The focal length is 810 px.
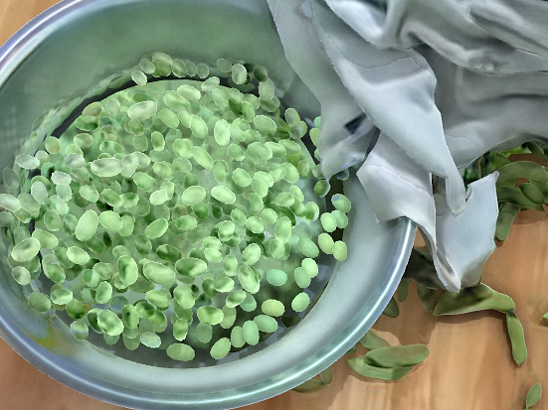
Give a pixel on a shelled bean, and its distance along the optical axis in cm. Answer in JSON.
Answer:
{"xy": [191, 266], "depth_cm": 41.9}

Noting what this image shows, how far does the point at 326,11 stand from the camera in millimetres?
424

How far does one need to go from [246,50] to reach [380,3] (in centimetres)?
11.1

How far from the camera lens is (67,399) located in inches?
17.77

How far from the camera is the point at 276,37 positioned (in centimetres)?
48.5

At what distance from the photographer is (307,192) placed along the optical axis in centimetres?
49.3

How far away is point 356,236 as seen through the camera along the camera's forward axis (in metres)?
0.462

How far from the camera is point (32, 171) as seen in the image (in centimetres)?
48.6

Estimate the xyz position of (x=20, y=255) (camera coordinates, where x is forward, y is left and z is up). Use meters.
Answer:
(0.412, 0.129, -0.026)

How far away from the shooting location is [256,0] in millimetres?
476

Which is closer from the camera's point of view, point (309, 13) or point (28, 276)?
point (28, 276)

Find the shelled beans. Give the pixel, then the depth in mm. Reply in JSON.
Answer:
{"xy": [249, 239], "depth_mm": 459}

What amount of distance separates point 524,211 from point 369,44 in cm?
18.0

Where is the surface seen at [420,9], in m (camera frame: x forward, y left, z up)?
(0.416, -0.075, 0.101)

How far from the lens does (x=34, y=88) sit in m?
0.457

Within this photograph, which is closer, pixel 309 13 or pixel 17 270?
pixel 17 270

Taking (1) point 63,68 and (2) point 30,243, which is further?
(1) point 63,68

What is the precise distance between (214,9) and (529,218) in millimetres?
245

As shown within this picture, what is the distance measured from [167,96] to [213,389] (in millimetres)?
183
